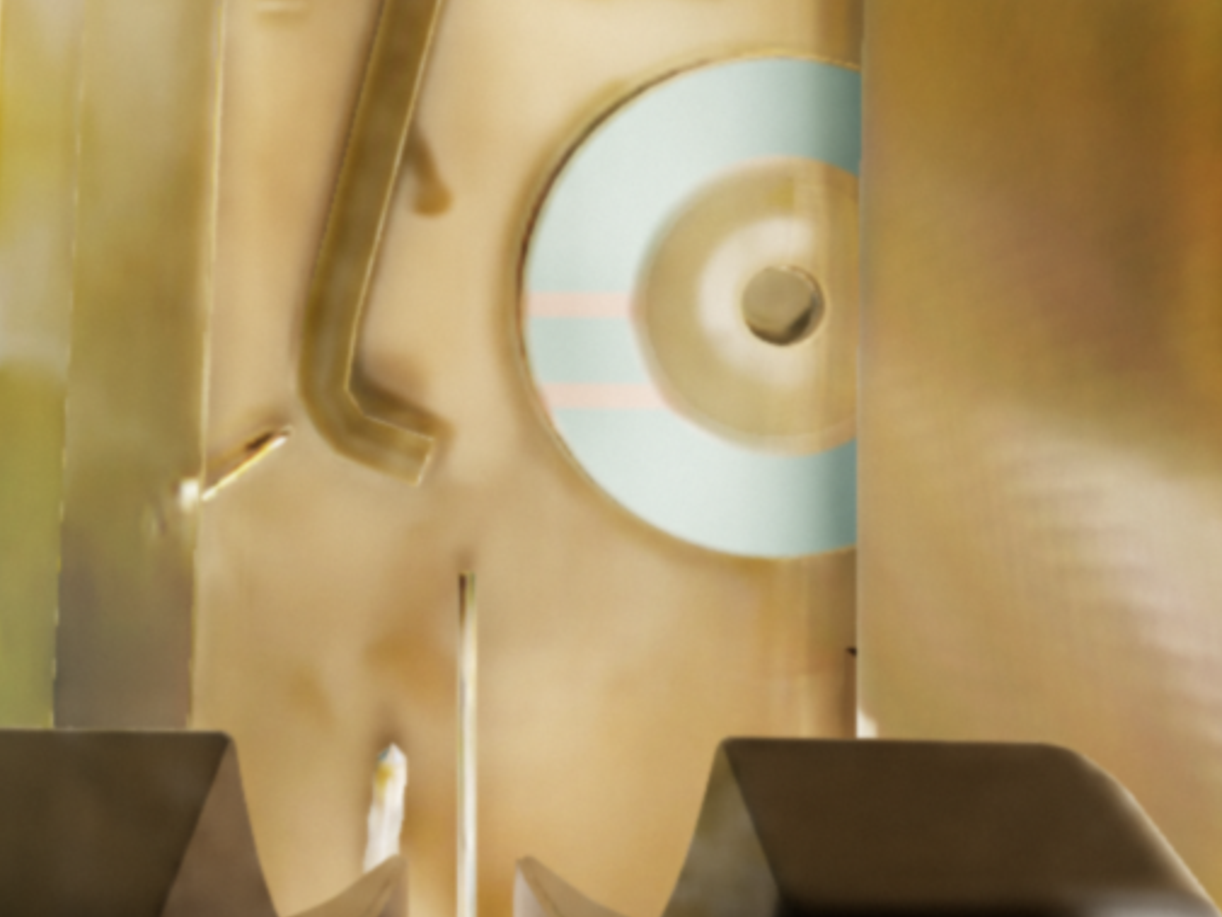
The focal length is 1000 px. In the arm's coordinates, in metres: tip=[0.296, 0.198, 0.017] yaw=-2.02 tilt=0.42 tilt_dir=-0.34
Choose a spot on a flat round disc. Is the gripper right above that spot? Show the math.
Flat round disc: pixel (785, 436)
Where the gripper would land: (475, 753)
Offset right in the picture: about 0.060 m
Offset up in the picture: about 0.064 m
Picture right, in the arm's axes = (cos(yaw), sin(yaw)) = (cos(-2.02), sin(-2.02)) = (-0.434, -0.901)
Picture up, in the arm's axes = (-sin(yaw), cos(yaw)) = (0.901, -0.434)
Move = offset right * picture right + offset up * picture up = 0.060 * (-0.434, -0.901) + 0.064 * (0.901, -0.434) = (0.032, -0.082) m
Target = tip + move = (0.296, 0.198) + (0.032, -0.082) = (0.328, 0.116) m
Distance to move = sqrt(0.032^2 + (-0.082)^2) = 0.088 m
Lined up (within 0.02 m)? 0.088 >= 0.02, so no
